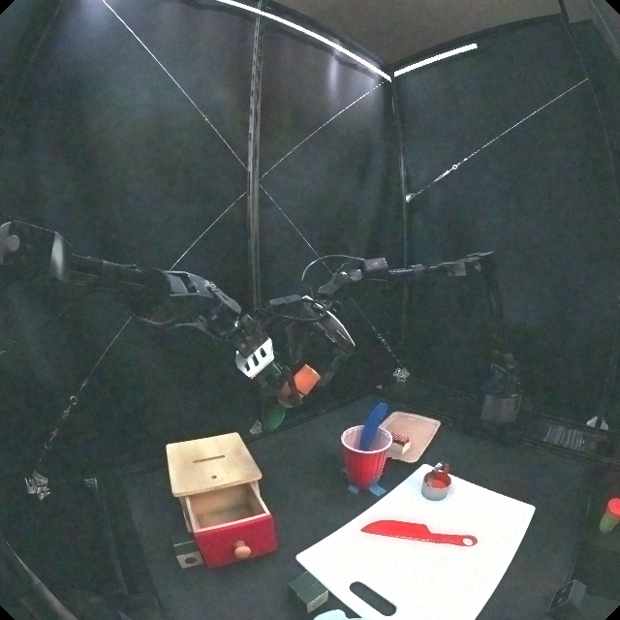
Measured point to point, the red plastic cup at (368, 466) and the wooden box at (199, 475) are 30.1 centimetres apart.
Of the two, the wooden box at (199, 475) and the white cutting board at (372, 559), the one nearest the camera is the white cutting board.
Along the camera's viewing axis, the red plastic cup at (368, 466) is 48.7 centimetres out.
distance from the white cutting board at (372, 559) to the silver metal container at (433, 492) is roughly 17.9 centimetres
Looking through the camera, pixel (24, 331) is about 36.8 centimetres away.
